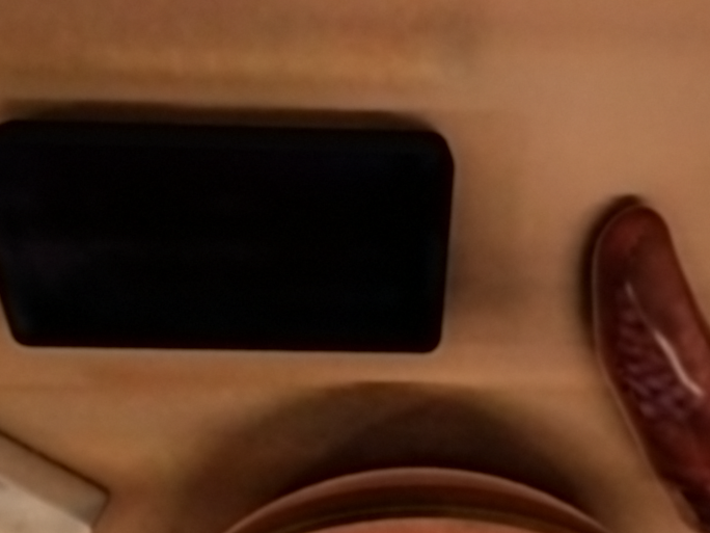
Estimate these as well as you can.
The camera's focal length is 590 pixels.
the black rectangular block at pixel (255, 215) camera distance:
16 cm.
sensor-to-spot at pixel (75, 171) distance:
16 cm.
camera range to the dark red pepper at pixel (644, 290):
17 cm.
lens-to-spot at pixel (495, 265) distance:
19 cm.
